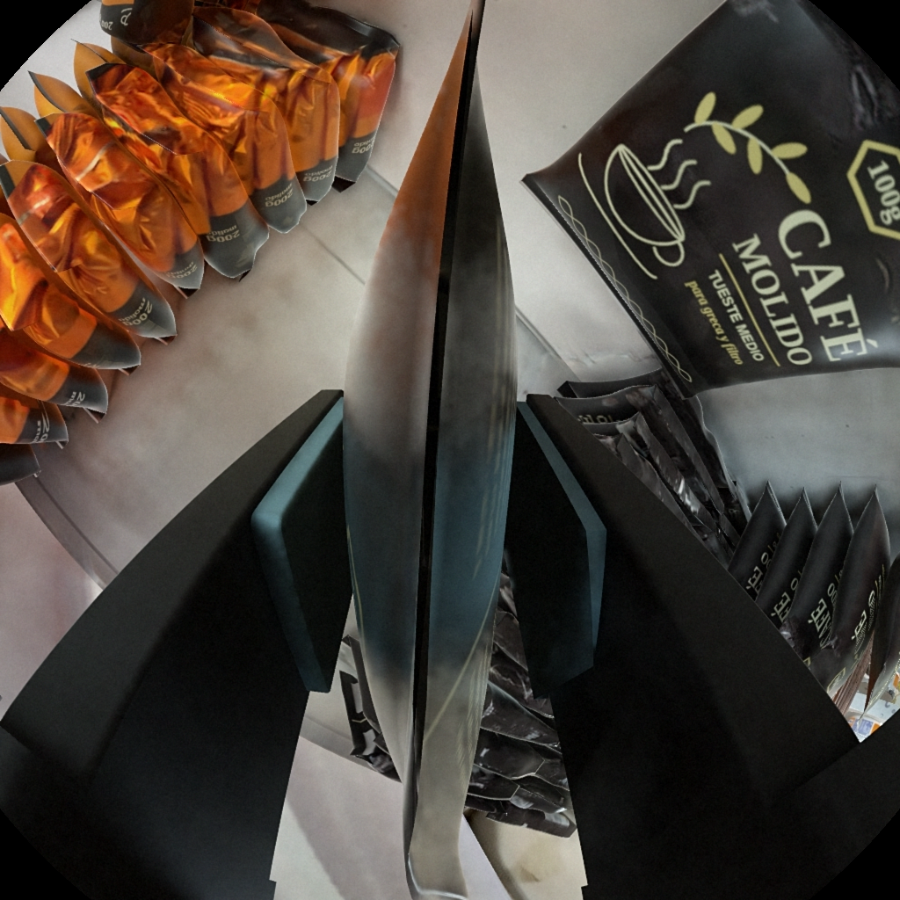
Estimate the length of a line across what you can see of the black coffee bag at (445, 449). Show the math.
Actual size: about 1.8 cm
Edges: (342, 443), (513, 453)
Size in the image = sqrt((513 - 342)^2 + (453 - 443)^2) = 171 px
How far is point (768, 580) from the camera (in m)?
0.186
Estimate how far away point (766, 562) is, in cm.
20.7
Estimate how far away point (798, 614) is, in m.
0.150
